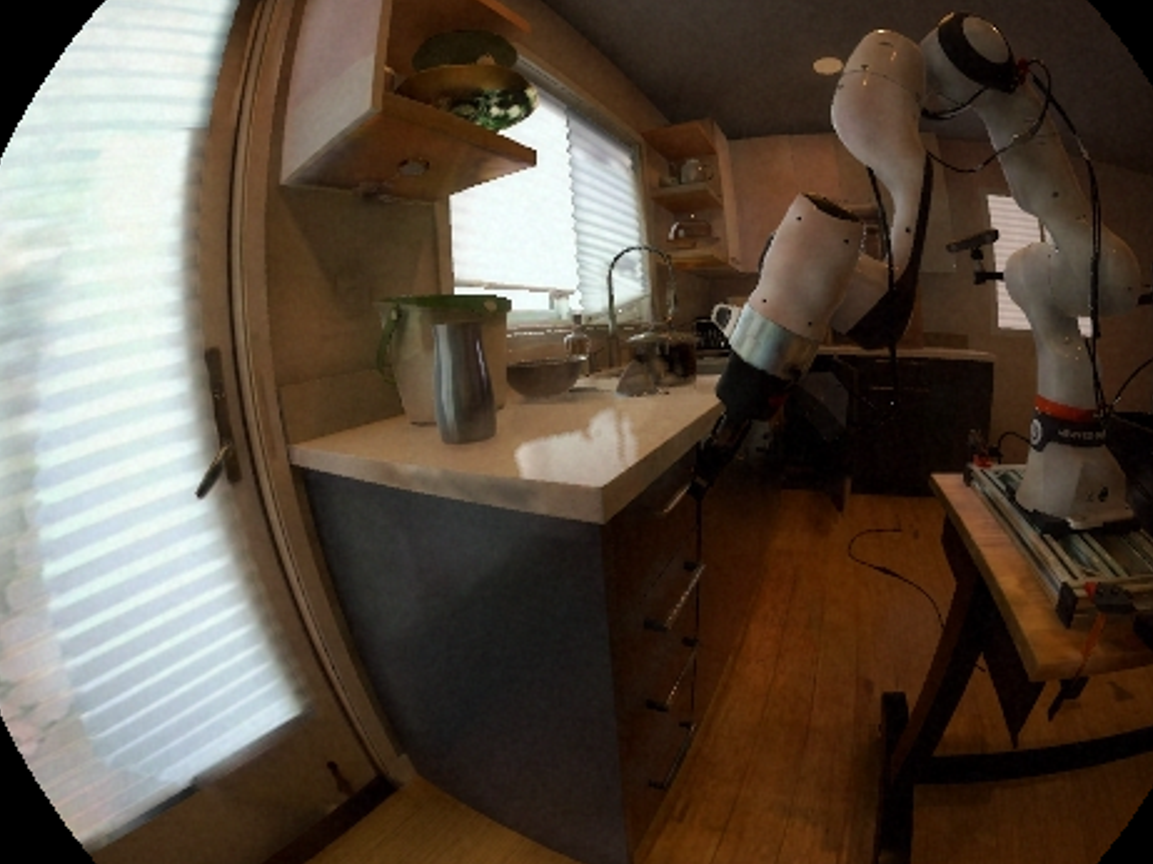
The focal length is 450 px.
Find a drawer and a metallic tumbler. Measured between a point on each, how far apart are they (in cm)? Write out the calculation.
Drawer: pixel (645, 732), depth: about 59.2 cm
Metallic tumbler: pixel (470, 400), depth: about 57.0 cm
Difference in the image plane: about 55.5 cm
Depth difference = 59.2 - 57.0 = 2.2 cm
Straight-line distance = sqrt(difference in the image plane^2 + depth difference^2) = sqrt(55.5^2 + 2.2^2) = 55.5 cm
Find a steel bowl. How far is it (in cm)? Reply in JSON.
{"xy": [552, 370], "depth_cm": 92.3}
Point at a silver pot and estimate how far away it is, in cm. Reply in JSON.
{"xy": [675, 368], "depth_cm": 97.2}
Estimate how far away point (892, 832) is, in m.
0.492
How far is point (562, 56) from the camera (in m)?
1.351
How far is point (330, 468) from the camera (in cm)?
61.7
